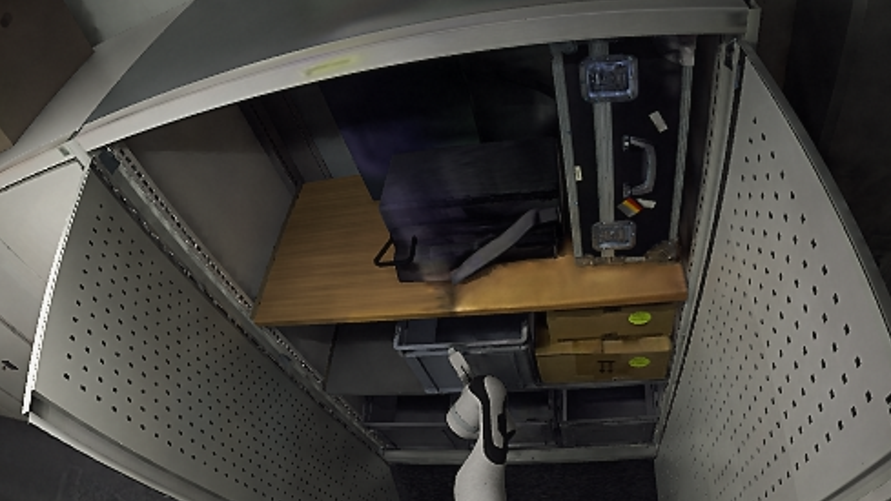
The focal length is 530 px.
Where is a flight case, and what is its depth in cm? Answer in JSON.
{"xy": [607, 143], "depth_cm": 102.4}
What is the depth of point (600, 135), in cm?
101.1
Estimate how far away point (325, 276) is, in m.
1.522
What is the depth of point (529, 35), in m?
0.707
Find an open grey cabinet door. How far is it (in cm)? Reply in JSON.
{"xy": [795, 354], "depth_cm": 61.4}
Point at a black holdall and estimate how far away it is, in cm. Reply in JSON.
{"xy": [469, 194], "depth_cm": 134.2}
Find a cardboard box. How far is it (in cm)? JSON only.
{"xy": [589, 367], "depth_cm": 164.0}
